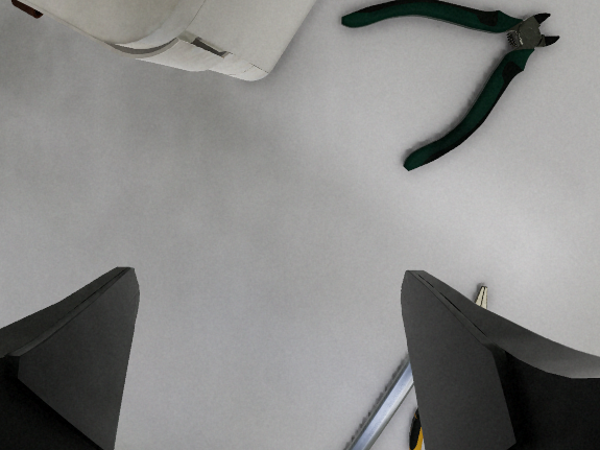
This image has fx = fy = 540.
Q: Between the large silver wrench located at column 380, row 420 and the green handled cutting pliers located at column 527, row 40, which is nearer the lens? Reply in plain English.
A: For the green handled cutting pliers located at column 527, row 40 versus the large silver wrench located at column 380, row 420, closer to the camera is the green handled cutting pliers.
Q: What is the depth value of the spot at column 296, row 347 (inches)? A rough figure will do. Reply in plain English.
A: In camera coordinates, the spot at column 296, row 347 has a depth of 17 inches.
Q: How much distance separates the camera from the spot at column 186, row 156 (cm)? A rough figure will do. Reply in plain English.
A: The camera is separated from the spot at column 186, row 156 by 41 centimetres.
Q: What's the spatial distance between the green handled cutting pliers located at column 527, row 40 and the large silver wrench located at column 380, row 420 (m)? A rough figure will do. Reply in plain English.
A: Measured in 3D, the distance from the green handled cutting pliers located at column 527, row 40 to the large silver wrench located at column 380, row 420 is 0.33 metres.
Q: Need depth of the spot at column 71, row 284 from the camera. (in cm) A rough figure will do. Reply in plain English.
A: The z-distance from the camera to the spot at column 71, row 284 is 44 centimetres.
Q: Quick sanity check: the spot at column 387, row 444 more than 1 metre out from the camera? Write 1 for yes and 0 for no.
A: 0
